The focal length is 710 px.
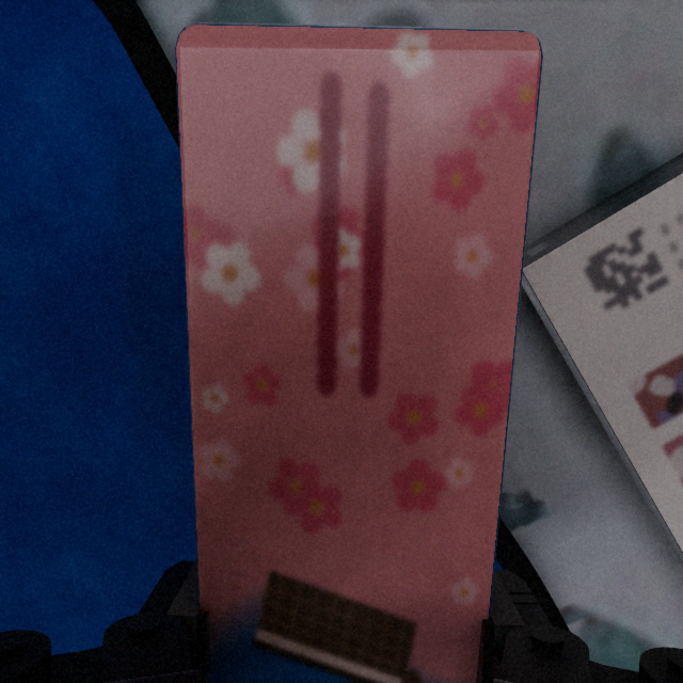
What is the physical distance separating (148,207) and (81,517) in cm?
9.5

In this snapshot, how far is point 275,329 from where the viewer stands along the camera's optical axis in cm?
10.3

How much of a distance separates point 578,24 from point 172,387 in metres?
0.142

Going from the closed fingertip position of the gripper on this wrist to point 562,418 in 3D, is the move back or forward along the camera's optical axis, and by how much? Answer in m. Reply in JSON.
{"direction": "forward", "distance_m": 0.058}

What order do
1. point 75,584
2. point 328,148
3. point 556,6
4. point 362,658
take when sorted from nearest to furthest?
point 328,148
point 362,658
point 556,6
point 75,584

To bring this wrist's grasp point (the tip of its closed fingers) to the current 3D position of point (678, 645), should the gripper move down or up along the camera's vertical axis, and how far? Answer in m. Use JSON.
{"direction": "down", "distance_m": 0.044}

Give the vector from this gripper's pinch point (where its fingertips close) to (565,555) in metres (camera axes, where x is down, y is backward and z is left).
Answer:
(0.013, -0.071, -0.068)

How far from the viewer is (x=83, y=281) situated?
19.0cm

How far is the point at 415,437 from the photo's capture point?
0.107 m

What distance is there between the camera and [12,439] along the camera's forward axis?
204 mm

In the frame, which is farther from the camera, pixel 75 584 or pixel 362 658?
pixel 75 584

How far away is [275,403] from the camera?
106 mm

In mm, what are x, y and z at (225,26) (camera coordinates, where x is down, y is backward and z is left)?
(-41, -92, 15)

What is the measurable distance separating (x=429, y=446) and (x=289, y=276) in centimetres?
3.3

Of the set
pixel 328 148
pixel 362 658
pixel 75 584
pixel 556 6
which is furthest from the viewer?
pixel 75 584

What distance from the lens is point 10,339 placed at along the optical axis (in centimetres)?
19.4

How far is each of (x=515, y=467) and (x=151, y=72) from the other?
0.148 m

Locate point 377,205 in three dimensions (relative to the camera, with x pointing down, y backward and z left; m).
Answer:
(-0.019, -0.097, -0.005)

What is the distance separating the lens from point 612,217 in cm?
17.2

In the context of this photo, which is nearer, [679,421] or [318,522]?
[318,522]

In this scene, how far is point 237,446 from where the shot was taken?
0.108 metres

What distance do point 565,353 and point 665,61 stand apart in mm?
78

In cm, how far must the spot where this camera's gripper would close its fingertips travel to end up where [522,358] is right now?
8.8

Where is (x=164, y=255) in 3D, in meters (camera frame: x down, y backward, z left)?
(-0.023, -0.188, 0.047)

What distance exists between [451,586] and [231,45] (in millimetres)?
87

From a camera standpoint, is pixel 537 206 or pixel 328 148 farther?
pixel 537 206

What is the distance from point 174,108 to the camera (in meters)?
0.177
